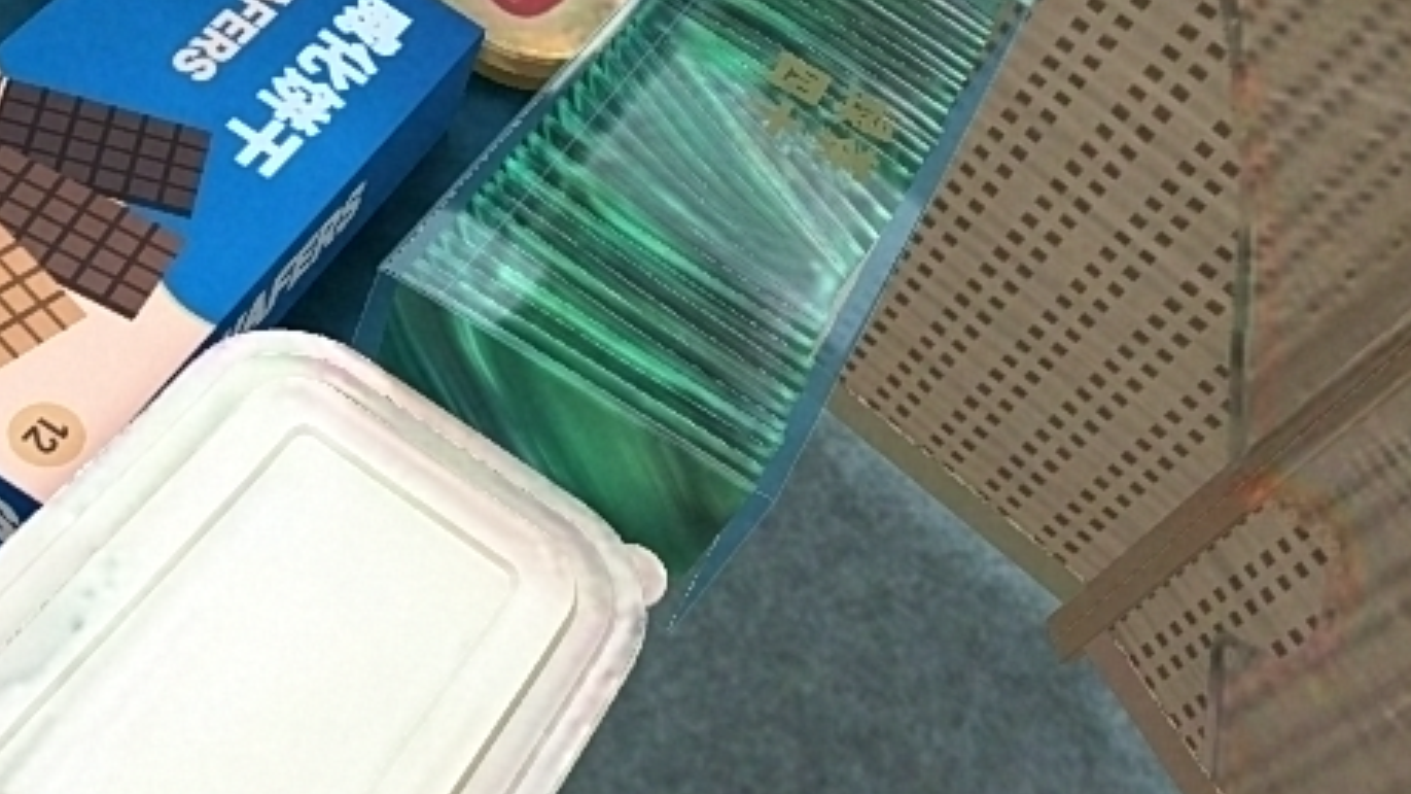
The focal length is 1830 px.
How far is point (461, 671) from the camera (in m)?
0.415
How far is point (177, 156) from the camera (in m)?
0.489
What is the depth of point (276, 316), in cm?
51.7
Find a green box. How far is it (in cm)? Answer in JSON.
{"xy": [659, 363], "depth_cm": 45.9}
